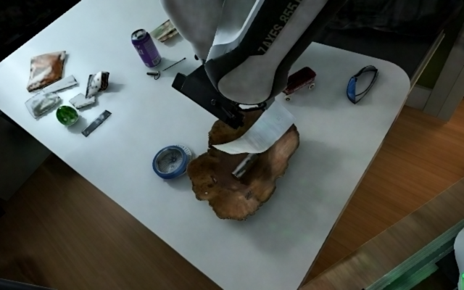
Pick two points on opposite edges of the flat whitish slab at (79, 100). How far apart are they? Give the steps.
Actual span: about 7.1 cm
Edges: (72, 104), (91, 96)
Span in pixels = sqrt((91 - 72)^2 + (104 - 96)^2) = 21 px
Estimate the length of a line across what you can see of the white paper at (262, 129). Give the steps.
Actual span: about 17.5 cm
Edges: (231, 153), (288, 111)
Span in pixels = sqrt((288 - 231)^2 + (153 - 111)^2) = 71 px
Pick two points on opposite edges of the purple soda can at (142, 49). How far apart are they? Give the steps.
Actual span: about 6.3 cm
Edges: (137, 52), (154, 44)
Span in pixels = sqrt((154 - 137)^2 + (52 - 44)^2) = 19 px
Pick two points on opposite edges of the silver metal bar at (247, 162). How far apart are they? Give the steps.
Actual span: about 8.3 cm
Edges: (234, 178), (256, 153)
Span in pixels = sqrt((256 - 234)^2 + (178 - 153)^2) = 33 px
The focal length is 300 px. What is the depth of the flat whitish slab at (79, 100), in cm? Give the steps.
Distance = focal length * actual span / span in pixels = 300 * 7.1 / 21 = 101.4 cm
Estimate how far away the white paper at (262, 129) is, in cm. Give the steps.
Distance = focal length * actual span / span in pixels = 300 * 17.5 / 71 = 73.9 cm
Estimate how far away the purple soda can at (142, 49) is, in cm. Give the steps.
Distance = focal length * actual span / span in pixels = 300 * 6.3 / 19 = 99.5 cm
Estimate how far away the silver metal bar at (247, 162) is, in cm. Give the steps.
Distance = focal length * actual span / span in pixels = 300 * 8.3 / 33 = 75.5 cm
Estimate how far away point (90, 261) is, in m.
1.53
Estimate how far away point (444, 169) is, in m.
1.40
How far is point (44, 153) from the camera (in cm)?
196.4
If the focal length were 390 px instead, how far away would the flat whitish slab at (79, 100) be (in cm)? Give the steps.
Distance = focal length * actual span / span in pixels = 390 * 7.1 / 21 = 131.9 cm
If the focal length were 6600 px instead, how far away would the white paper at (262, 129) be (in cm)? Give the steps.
Distance = focal length * actual span / span in pixels = 6600 * 17.5 / 71 = 1626.8 cm
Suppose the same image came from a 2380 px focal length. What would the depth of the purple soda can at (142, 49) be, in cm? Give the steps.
Distance = focal length * actual span / span in pixels = 2380 * 6.3 / 19 = 789.2 cm
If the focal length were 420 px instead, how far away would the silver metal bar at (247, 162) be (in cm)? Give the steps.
Distance = focal length * actual span / span in pixels = 420 * 8.3 / 33 = 105.6 cm
